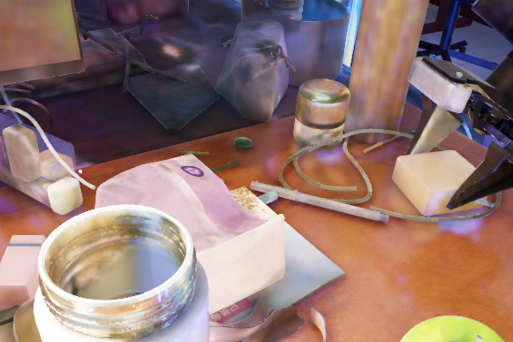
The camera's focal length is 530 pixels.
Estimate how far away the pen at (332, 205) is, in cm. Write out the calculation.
Physical size: about 14.8 cm
Edge pixels: (250, 183), (388, 220)
Apparent size = sqrt((388 - 250)^2 + (220 - 183)^2) = 143 px
Depth = focal length * physical size / apparent size = 530 * 14.8 / 143 = 54.9 cm
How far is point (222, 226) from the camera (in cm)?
41.1
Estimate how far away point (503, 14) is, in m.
0.497
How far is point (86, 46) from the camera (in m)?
0.772
